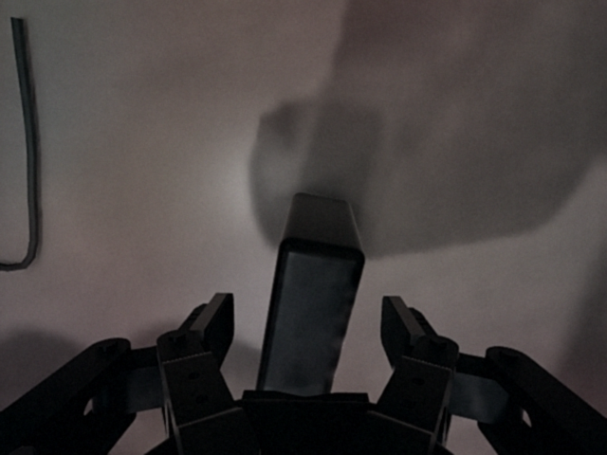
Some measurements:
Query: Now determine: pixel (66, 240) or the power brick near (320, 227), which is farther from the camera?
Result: pixel (66, 240)
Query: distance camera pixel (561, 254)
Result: 24 centimetres
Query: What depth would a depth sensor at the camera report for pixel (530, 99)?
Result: 21 centimetres
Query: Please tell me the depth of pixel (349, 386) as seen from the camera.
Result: 29 centimetres
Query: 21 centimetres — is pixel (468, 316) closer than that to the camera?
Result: no
